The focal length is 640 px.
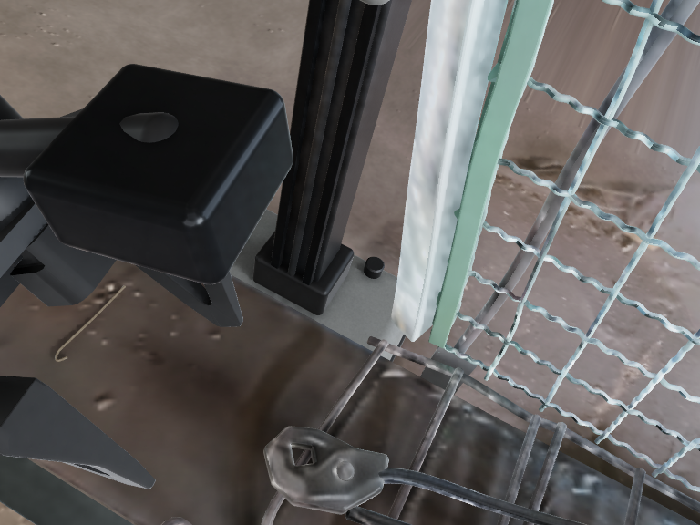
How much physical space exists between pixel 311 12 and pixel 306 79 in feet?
0.321

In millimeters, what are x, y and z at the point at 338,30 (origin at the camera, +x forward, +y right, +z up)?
(771, -14, 279)

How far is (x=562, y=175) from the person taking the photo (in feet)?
0.886

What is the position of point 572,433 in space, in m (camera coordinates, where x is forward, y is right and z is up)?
(0.395, 0.137, -0.105)

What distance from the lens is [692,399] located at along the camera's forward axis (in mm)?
319

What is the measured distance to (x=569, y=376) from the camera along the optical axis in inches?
14.19

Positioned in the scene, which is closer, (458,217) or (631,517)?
(458,217)

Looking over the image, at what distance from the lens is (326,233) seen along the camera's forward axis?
42.72 inches

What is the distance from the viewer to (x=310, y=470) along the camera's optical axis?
0.334 metres

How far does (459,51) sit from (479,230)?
3.93 inches

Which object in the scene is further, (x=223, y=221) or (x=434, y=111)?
(x=434, y=111)

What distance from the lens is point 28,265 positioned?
0.180m

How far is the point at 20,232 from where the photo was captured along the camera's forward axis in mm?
168

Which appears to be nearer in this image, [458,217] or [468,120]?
[468,120]

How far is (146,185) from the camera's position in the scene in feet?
0.399

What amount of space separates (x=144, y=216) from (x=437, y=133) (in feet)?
0.566

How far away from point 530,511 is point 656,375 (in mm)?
97
